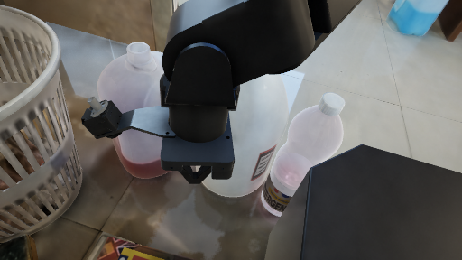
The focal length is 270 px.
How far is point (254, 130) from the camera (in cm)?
40.0
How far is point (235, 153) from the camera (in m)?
0.427
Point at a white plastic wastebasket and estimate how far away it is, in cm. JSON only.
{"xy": [18, 22], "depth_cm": 38.7}
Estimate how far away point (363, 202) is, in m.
0.284
